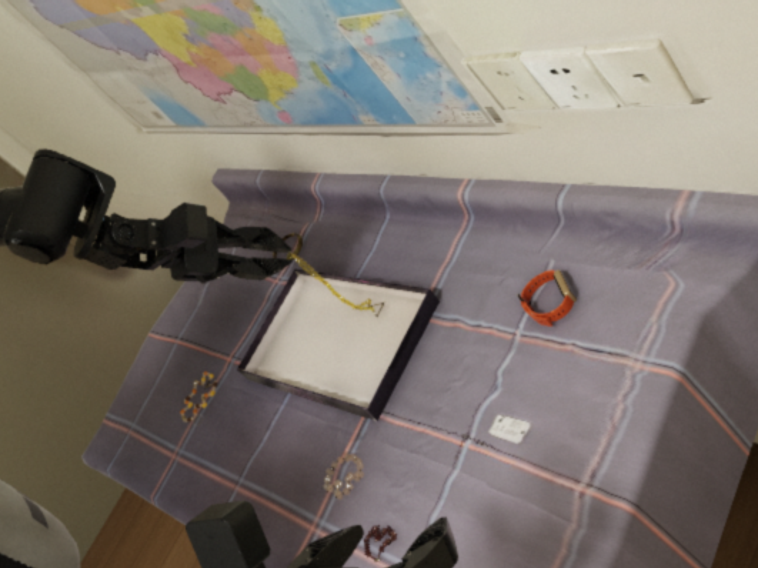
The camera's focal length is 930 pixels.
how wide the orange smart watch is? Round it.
approx. 6 cm
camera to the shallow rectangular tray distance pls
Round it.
approx. 143 cm
